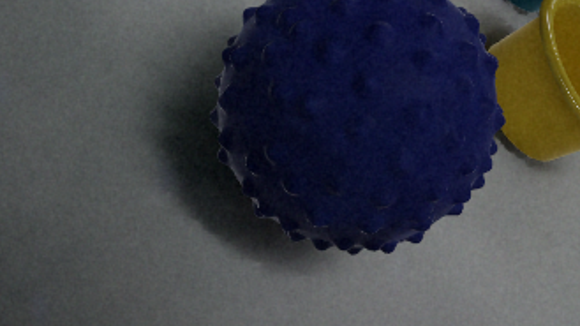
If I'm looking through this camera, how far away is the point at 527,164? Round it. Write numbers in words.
Twelve inches
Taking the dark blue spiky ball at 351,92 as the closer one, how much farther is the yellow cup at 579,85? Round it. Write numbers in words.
Seven inches
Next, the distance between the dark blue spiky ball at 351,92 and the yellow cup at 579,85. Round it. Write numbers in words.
Nine inches
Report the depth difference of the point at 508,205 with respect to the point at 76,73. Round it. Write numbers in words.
Four inches
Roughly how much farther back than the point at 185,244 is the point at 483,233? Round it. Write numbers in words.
Three inches
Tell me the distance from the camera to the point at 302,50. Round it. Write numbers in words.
Five inches
